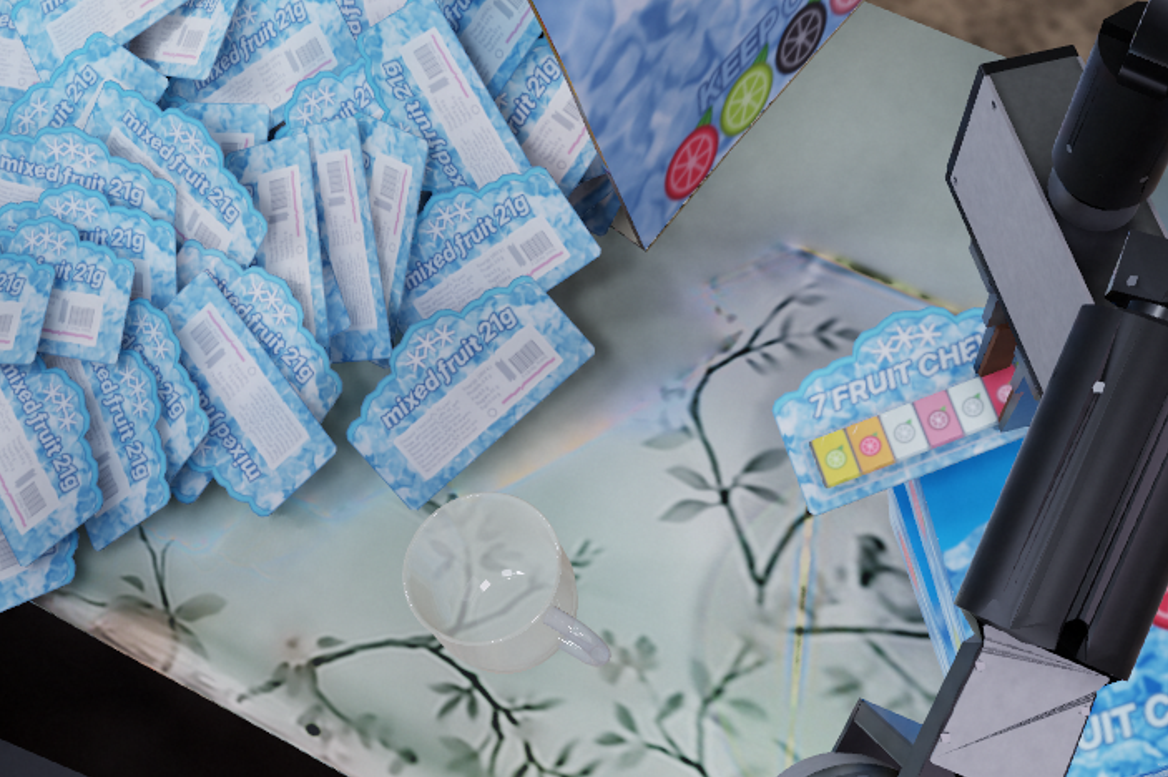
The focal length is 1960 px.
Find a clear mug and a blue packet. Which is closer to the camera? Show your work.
Clear mug: at (512, 578), depth ≈ 113.3 cm
Blue packet: at (902, 392), depth ≈ 94.5 cm
Comparison: 94.5 < 113.3
Closer: blue packet
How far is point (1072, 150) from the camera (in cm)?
73.7
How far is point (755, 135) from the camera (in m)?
1.252
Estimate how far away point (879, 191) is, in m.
1.229
